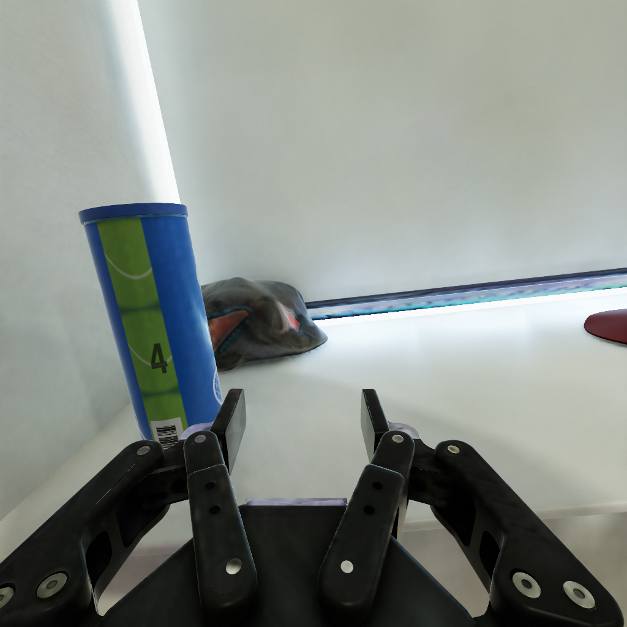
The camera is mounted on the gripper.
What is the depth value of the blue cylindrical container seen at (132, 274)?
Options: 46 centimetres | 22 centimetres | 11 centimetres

22 centimetres

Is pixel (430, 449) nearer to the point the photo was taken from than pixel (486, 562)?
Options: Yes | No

No

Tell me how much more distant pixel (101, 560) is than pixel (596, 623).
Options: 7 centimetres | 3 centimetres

3 centimetres

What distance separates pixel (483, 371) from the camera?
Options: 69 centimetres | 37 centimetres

37 centimetres

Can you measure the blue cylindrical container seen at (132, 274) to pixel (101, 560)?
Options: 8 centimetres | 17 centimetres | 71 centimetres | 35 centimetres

17 centimetres

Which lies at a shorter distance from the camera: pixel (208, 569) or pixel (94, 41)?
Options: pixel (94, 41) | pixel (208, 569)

pixel (208, 569)

